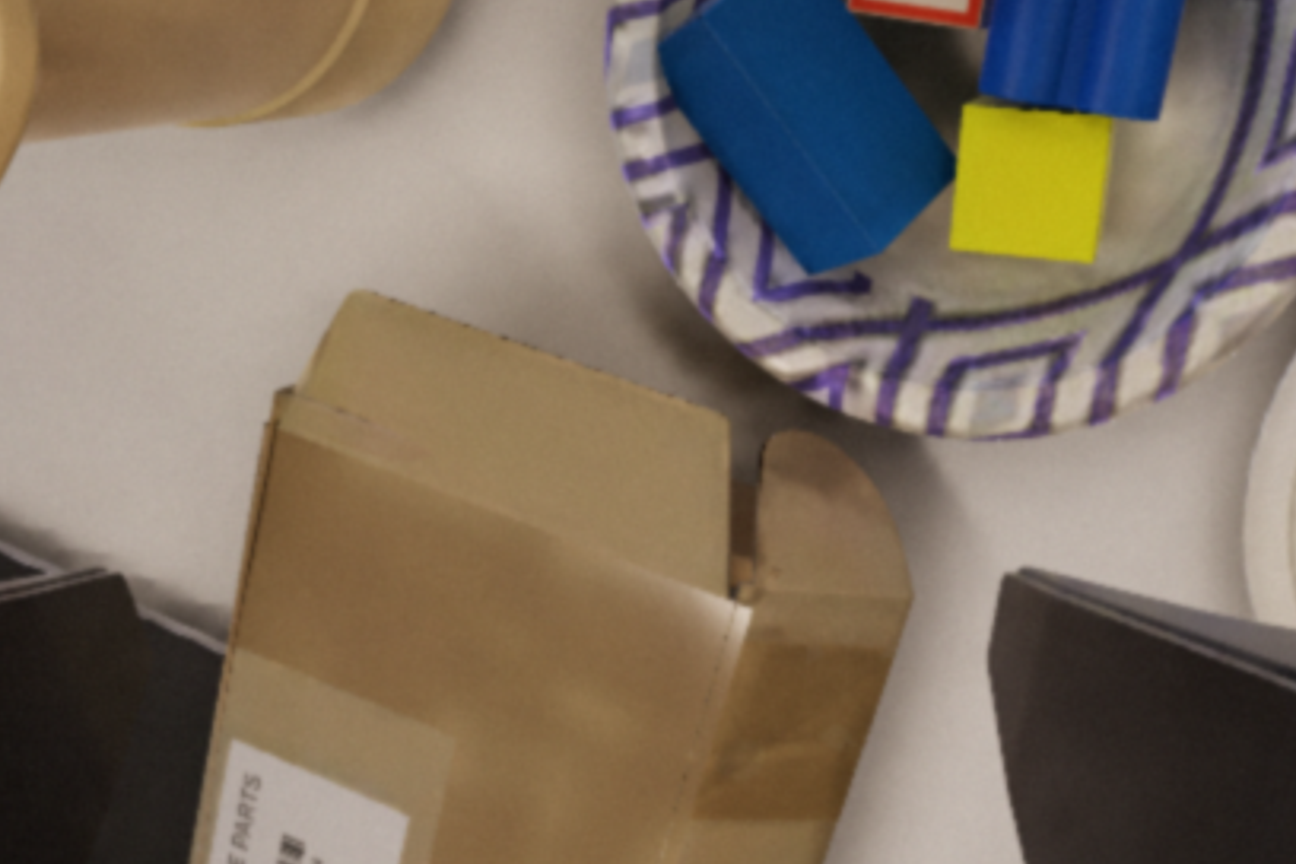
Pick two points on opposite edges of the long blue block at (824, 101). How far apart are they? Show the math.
True span ~ 4.0 cm
Edge pixels: (727, 172), (885, 57)
Span in the image = sqrt((885 - 727)**2 + (172 - 57)**2) = 195 px
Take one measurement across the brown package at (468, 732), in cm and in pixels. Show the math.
True span ~ 15.4 cm
Edge pixels: (219, 690), (847, 797)
Span in the image = sqrt((847 - 219)**2 + (797 - 690)**2) = 637 px
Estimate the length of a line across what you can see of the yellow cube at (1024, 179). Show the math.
True span ~ 3.0 cm
Edge pixels: (956, 171), (1108, 190)
Span in the image = sqrt((1108 - 956)**2 + (190 - 171)**2) = 153 px
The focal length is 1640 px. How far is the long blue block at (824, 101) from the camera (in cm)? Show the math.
Depth = focal length * true span / span in the image = 1640 * 4.0 / 195 = 33.6 cm
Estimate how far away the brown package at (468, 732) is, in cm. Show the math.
Depth = focal length * true span / span in the image = 1640 * 15.4 / 637 = 39.6 cm
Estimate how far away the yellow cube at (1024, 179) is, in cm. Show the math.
Depth = focal length * true span / span in the image = 1640 * 3.0 / 153 = 32.2 cm
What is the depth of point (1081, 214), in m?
0.33
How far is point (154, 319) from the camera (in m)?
0.43
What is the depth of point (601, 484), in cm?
35.6
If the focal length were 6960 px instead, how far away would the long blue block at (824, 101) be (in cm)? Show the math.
Depth = focal length * true span / span in the image = 6960 * 4.0 / 195 = 142.8 cm
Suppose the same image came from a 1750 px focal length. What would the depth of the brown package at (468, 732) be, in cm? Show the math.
Depth = focal length * true span / span in the image = 1750 * 15.4 / 637 = 42.3 cm
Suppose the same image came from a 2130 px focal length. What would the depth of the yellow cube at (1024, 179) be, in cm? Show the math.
Depth = focal length * true span / span in the image = 2130 * 3.0 / 153 = 41.8 cm
